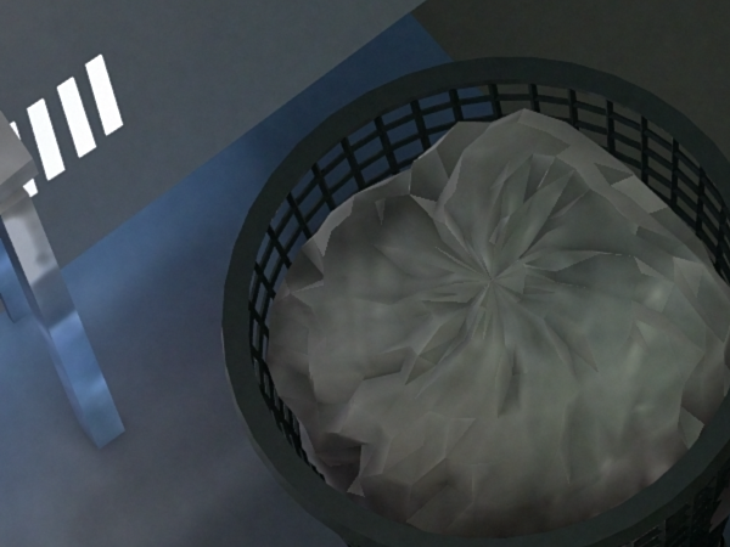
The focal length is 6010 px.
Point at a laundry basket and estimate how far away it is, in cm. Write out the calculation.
Pixel: (467, 443)
Endpoints: (325, 524), (721, 151)
Span in the image = √((721 - 325)² + (524 - 151)²) = 544 px
Real span ≈ 42.8 cm
Distance = focal length · real span / span in the image = 6010 · 42.8 / 544 = 472.8 cm
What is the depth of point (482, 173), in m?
4.63
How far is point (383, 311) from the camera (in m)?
4.60
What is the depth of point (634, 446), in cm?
462.6
